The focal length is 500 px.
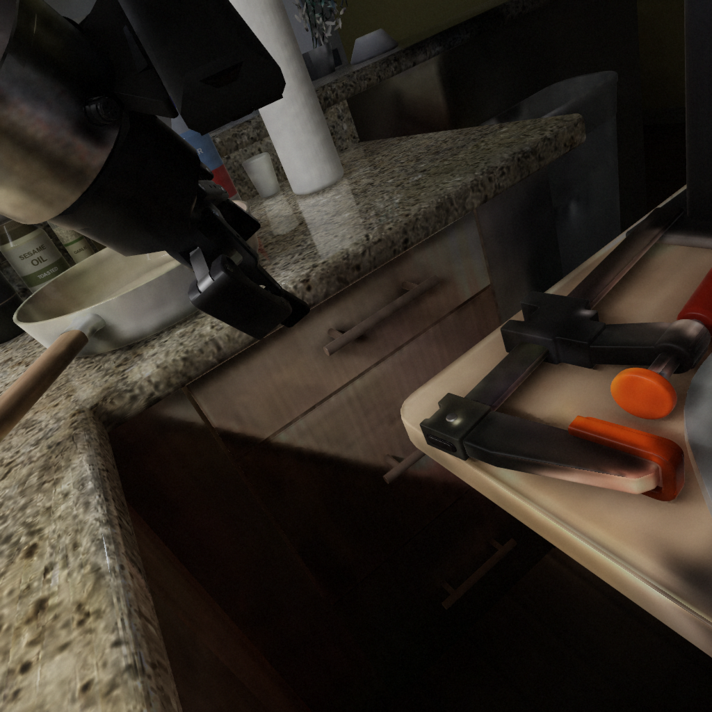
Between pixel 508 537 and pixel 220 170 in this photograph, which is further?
pixel 508 537

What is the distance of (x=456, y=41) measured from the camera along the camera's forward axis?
1.043 m

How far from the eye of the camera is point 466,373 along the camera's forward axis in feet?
1.012

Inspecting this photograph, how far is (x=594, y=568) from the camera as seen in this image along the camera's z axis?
20.4cm

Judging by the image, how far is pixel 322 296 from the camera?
1.702 feet

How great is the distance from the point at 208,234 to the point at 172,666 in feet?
0.924

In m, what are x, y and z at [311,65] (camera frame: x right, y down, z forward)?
(-0.104, -0.685, 1.186)

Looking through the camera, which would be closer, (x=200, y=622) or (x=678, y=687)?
(x=200, y=622)

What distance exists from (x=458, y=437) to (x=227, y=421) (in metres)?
0.356

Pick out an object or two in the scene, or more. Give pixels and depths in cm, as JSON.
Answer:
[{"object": "cupboard drawer", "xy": [451, 557], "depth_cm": 82.1}, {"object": "white cup", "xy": [258, 168], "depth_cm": 83.9}, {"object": "plant", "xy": [313, 60], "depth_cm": 117.7}, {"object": "clamp", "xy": [656, 344], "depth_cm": 24.2}]

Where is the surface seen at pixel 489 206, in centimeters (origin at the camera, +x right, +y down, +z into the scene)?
(17.0, -19.0, 64.0)

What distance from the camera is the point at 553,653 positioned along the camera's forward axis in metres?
0.935

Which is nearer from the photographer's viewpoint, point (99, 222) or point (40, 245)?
point (99, 222)

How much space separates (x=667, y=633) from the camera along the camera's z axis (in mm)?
897

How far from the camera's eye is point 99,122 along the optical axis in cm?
20.4

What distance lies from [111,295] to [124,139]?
0.505 meters

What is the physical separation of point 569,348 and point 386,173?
20.68 inches

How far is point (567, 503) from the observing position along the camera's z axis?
0.215 m
